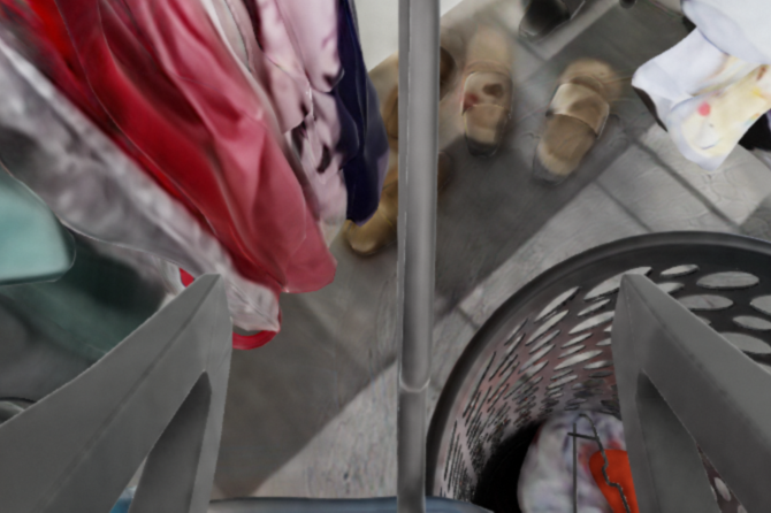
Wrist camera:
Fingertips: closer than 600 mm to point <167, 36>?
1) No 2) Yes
2

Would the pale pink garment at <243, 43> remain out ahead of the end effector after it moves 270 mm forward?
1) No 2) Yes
2

